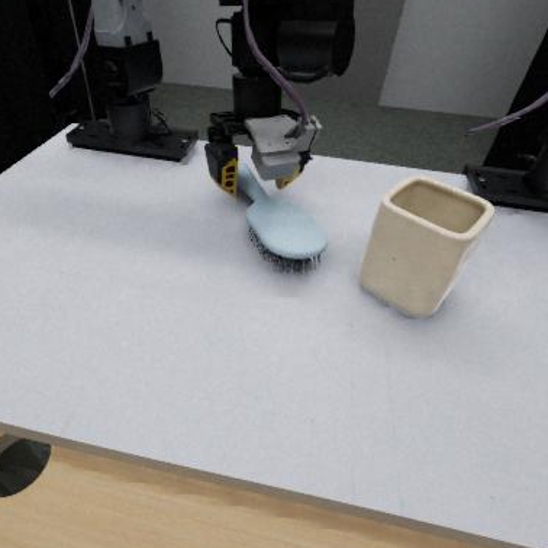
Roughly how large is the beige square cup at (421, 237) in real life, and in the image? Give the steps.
Actual size ≈ 12.5 cm
Opposite edges: (387, 302), (449, 185)
Apparent size = √((449 - 387)² + (302 - 185)²) = 132 px
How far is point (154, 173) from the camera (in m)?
0.567
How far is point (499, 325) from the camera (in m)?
0.371
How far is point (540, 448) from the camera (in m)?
0.281
